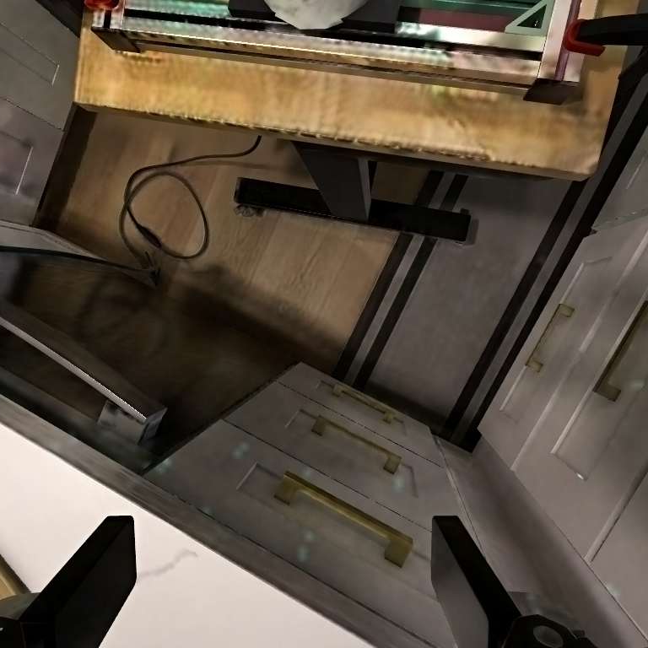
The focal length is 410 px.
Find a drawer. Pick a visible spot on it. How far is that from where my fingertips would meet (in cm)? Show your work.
Where the fingertips would meet: at (285, 520), depth ≈ 13.1 cm
Drawer: at (415, 443), depth ≈ 84.3 cm
Forward = object depth - fingertip depth = 84.3 - 13.1 = 71.2 cm
Right of the fingertips ≈ 22.5 cm
Down from the fingertips ≈ 18.3 cm
Total distance = √(forward² + right² + down²) = √(71.2² + 22.5² + 18.3²) = 76.9 cm
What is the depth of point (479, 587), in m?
0.088
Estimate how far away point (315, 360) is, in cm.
120.4
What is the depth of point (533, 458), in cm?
70.0
